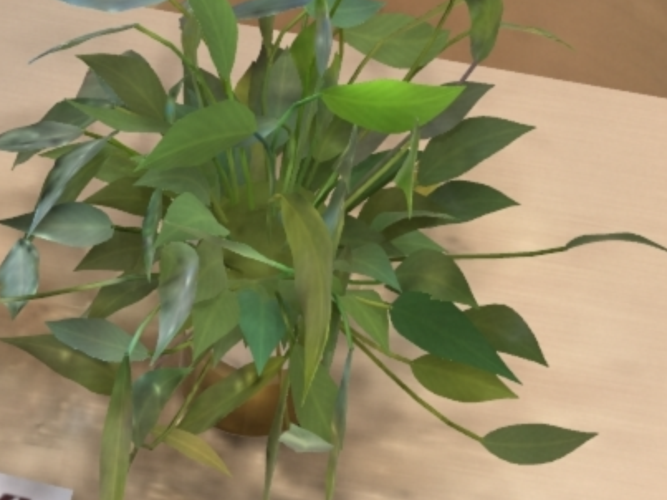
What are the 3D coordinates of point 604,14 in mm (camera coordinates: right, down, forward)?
(203, -176, 3276)

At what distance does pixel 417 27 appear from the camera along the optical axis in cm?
287.2

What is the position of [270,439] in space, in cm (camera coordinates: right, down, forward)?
(-3.9, 11.9, 273.4)

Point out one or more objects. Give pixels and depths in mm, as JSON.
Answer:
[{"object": "potted plant", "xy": [259, 292], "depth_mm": 2760}]

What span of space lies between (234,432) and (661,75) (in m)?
0.548

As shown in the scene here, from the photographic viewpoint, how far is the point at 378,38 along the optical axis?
9.381 feet

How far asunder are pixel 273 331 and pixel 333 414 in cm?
7.6

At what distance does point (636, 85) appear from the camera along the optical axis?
10.811 feet

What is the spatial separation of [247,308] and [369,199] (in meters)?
0.115

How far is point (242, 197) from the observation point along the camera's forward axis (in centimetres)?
280.3

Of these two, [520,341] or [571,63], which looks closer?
[520,341]

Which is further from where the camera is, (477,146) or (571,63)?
(571,63)

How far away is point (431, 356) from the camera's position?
2.704 metres

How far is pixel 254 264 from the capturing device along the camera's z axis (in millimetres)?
2786

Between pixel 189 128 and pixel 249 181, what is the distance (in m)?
0.136

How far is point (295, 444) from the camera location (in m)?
2.660

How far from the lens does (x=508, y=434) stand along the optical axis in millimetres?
2720

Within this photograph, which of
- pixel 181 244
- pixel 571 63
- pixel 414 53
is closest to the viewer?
pixel 181 244
